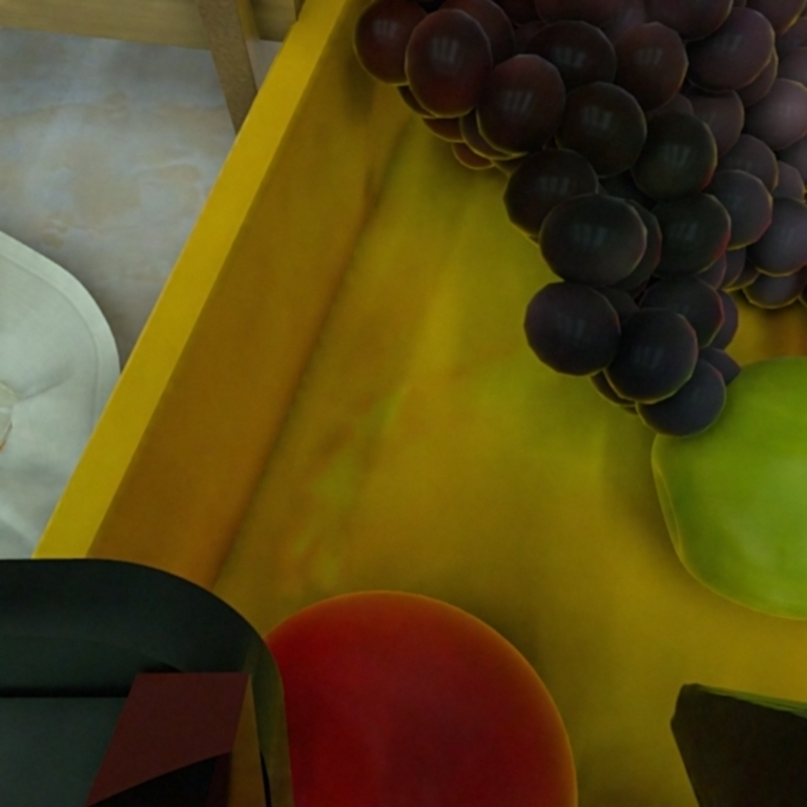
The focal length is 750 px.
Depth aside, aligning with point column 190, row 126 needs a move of 8 cm left and 7 cm up.
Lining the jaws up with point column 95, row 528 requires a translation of 7 cm left and 1 cm up.
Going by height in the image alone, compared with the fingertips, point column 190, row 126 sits higher.
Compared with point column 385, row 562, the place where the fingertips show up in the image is lower.
